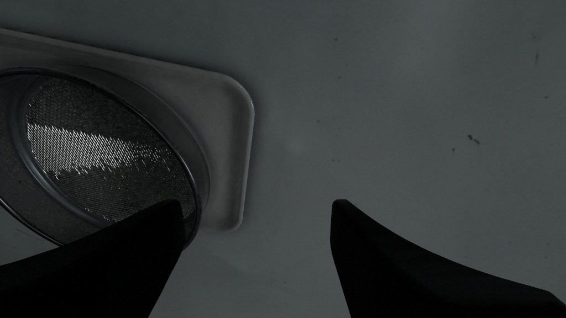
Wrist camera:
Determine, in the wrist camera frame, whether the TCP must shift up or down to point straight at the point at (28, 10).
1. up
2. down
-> 1
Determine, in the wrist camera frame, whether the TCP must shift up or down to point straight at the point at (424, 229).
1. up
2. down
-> 2
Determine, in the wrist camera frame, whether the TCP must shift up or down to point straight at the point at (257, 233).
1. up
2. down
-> 2
